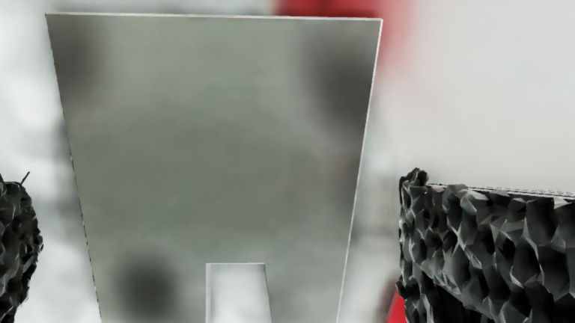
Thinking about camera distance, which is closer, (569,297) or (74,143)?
(569,297)

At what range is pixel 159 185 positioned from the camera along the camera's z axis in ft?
0.313

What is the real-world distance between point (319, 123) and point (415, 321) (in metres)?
0.035

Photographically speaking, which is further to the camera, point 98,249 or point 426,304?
point 98,249

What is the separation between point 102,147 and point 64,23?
22 millimetres

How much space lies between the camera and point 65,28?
8.8 cm

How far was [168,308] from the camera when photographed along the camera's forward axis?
103mm

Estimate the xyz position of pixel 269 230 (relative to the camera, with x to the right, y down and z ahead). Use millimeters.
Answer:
(-3, 13, 96)

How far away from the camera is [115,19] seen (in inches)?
3.44

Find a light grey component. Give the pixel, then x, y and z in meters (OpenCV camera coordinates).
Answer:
[171,135], at (-0.020, -0.005, 0.092)

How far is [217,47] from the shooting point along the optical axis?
0.087m

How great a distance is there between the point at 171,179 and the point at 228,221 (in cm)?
1.3

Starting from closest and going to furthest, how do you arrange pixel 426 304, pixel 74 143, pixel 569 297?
pixel 569 297 → pixel 426 304 → pixel 74 143

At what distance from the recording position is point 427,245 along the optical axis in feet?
0.239

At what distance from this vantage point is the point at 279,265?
0.098 meters

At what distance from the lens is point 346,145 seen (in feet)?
0.297

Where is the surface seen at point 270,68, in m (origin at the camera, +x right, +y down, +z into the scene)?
(-0.003, -0.015, 0.088)
